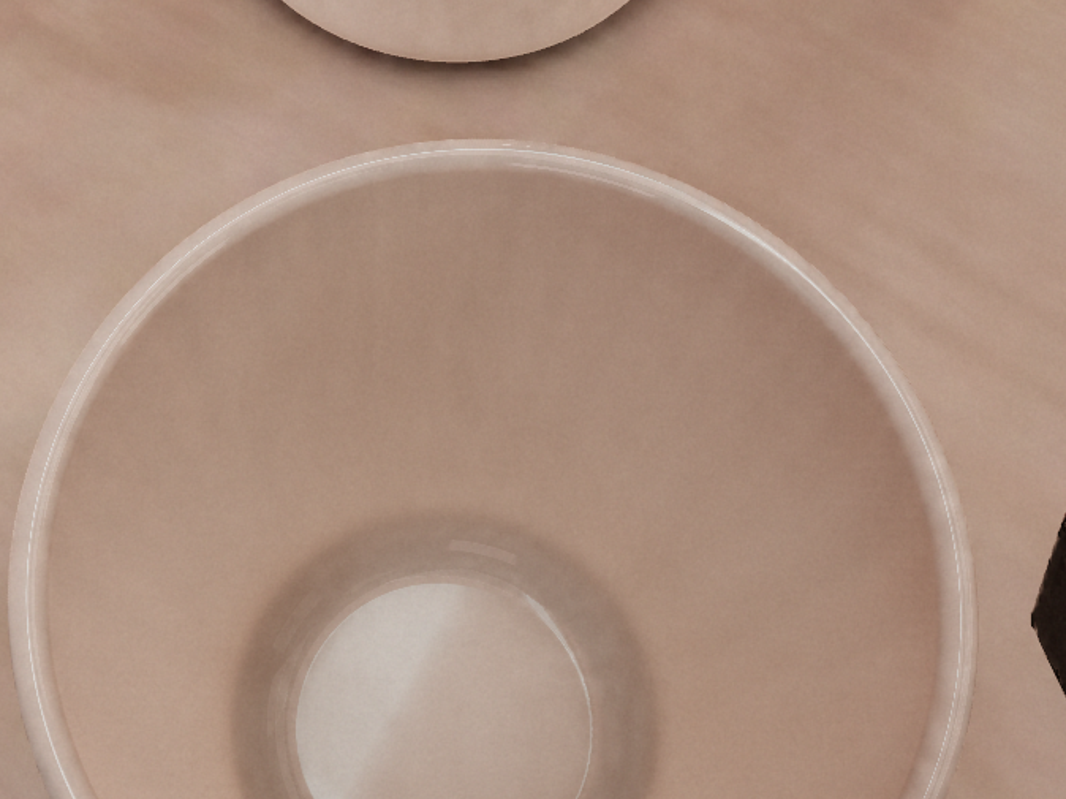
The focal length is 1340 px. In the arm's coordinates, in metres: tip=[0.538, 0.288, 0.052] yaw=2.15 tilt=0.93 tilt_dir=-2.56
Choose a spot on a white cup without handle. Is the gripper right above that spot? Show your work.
White cup without handle: pixel (639, 739)
Spot straight below the gripper: (466, 698)
Error right in the picture ≈ 0.024 m
Error up in the picture ≈ -0.007 m
Picture right, in the arm's axes = (cos(yaw), sin(yaw)) = (cos(2.15), sin(2.15)) = (-0.547, 0.837)
Picture up, in the arm's axes = (-sin(yaw), cos(yaw)) = (-0.837, -0.547)
Move = error right × picture right + error up × picture up = 0.024 × (-0.547, 0.837) + (-0.007) × (-0.837, -0.547) = (-0.007, 0.024) m
Target = tip + move = (0.538, 0.288) + (-0.007, 0.024) = (0.531, 0.312) m
Length of the move = √((-0.007)² + 0.024²) = 0.025 m
Lined up (within 0.02 m)? 0.025 ≥ 0.02, so no
